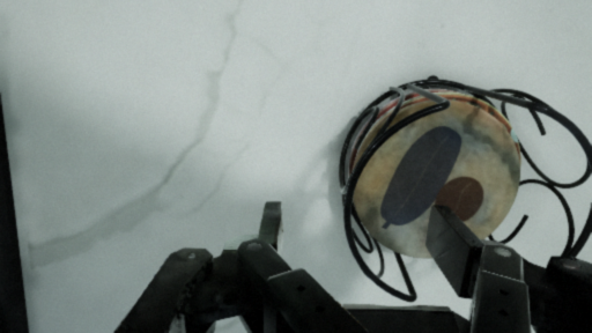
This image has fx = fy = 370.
### Depth of the surface at (431, 2) from the viewer?
Around 226 millimeters.

### Estimate how far from the lens the surface at (322, 46) is.
Around 234 millimeters.

### How distant is the surface at (362, 21) from the surface at (266, 282)?
Around 184 millimeters.

